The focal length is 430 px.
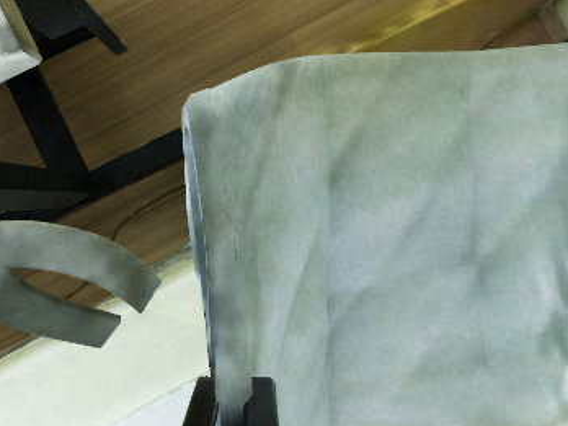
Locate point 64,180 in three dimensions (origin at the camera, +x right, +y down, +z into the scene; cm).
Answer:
(-44.7, -6.7, 84.0)

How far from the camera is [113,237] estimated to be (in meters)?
1.11

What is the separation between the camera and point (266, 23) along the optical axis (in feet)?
3.72

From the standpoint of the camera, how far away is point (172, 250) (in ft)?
3.70

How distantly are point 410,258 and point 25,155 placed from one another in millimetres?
1188

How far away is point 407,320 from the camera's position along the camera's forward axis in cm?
20.6

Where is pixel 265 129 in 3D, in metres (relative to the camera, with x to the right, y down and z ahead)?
(-0.006, -0.025, 0.128)

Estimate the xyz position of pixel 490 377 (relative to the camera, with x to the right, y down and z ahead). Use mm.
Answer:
(102, 81, 222)

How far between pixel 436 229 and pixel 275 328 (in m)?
0.10

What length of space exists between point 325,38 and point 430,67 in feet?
3.40

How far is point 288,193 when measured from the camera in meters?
0.14

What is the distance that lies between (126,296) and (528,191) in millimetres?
202

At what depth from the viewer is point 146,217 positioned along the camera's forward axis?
3.684 ft

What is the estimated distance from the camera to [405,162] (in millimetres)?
192

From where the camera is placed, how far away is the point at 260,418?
9.1cm

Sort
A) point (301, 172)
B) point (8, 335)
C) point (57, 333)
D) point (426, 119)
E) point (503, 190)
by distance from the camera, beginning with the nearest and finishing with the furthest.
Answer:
point (57, 333), point (301, 172), point (426, 119), point (503, 190), point (8, 335)

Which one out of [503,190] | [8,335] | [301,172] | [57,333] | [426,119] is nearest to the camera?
[57,333]

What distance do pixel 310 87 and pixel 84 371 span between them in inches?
6.99

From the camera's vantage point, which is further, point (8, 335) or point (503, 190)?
point (8, 335)

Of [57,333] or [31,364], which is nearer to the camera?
[57,333]

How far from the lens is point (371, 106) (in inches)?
6.97

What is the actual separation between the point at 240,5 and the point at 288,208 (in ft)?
3.74
